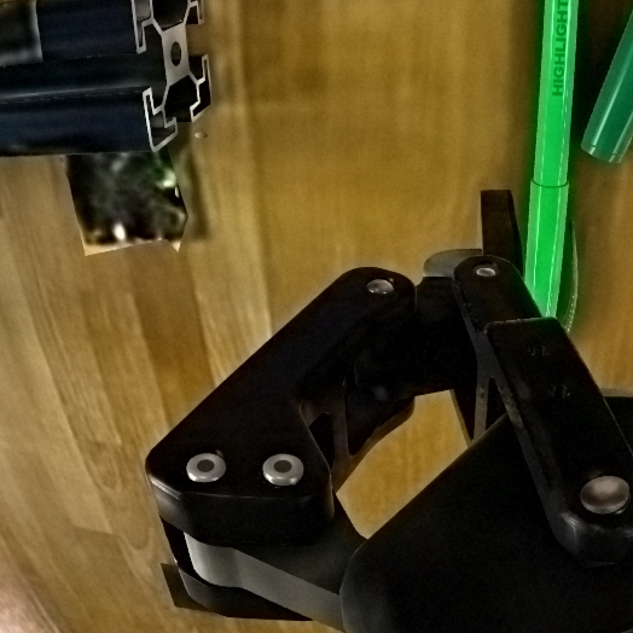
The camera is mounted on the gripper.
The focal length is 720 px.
Q1. How far off is the green pen seen at (x=552, y=97) from whoever took this picture? Use a full sentence.
A1. Seen from the camera, the green pen seen at (x=552, y=97) lies at a depth of 181 millimetres.

Q2. How far off is the spot at (x=379, y=551) from whoever took this picture? Use a full sentence.
A2. Seen from the camera, the spot at (x=379, y=551) lies at a depth of 78 millimetres.

Q3. How far off is the spot at (x=286, y=384) from whoever took this picture? Use a full sentence.
A3. Seen from the camera, the spot at (x=286, y=384) lies at a depth of 100 millimetres.

Q4. How far off is the spot at (x=539, y=296) from whoever took this picture? Use a full sentence.
A4. Seen from the camera, the spot at (x=539, y=296) lies at a depth of 214 millimetres.

Q5. How far off is the spot at (x=160, y=85) from whoever took this picture? Use a full sentence.
A5. Seen from the camera, the spot at (x=160, y=85) lies at a depth of 186 millimetres.

Q6. How far off is the spot at (x=236, y=56) from whoever took this picture? Use a full sentence.
A6. Seen from the camera, the spot at (x=236, y=56) lies at a depth of 208 millimetres.

Q7. what is distance of the spot at (x=244, y=344) to the camera
Use a full sentence.
A7. Seen from the camera, the spot at (x=244, y=344) lies at a depth of 267 millimetres.

Q8. Please tell me the depth of the spot at (x=100, y=125) as seen from the camera. Use a full sentence.
A8. The spot at (x=100, y=125) lies at roughly 181 millimetres from the camera.

